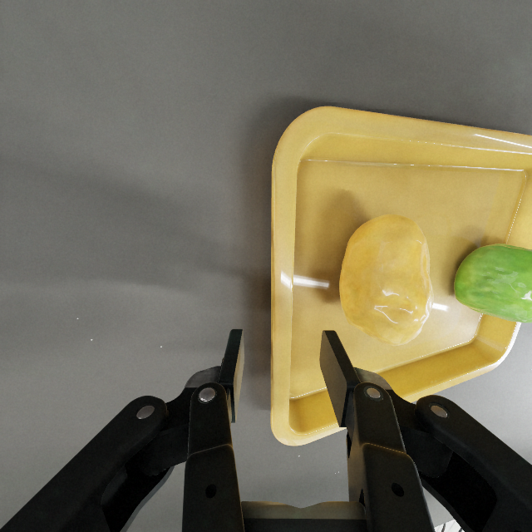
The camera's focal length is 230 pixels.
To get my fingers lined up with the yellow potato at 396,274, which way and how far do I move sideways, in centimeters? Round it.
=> right 7
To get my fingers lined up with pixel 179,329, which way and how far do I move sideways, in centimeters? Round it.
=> left 7
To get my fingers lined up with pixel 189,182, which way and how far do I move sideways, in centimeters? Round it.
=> left 6
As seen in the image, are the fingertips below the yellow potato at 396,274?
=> yes
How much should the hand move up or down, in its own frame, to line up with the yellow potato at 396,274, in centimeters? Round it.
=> up 3
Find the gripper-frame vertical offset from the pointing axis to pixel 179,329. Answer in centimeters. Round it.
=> down 2
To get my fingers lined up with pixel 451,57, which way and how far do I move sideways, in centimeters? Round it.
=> right 14
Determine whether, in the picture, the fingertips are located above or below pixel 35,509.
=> above
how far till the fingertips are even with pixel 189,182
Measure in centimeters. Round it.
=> 5
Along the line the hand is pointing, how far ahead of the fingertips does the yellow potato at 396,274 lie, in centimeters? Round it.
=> 3
